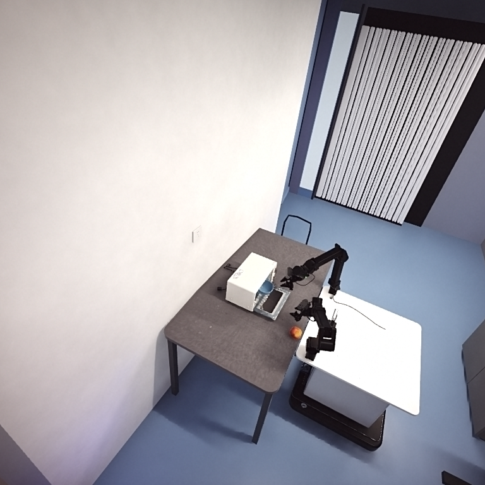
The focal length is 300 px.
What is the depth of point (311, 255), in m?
2.586
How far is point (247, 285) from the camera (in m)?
1.903
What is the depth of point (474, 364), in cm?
260.6
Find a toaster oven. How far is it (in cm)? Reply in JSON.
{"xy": [248, 282], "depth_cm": 192.3}
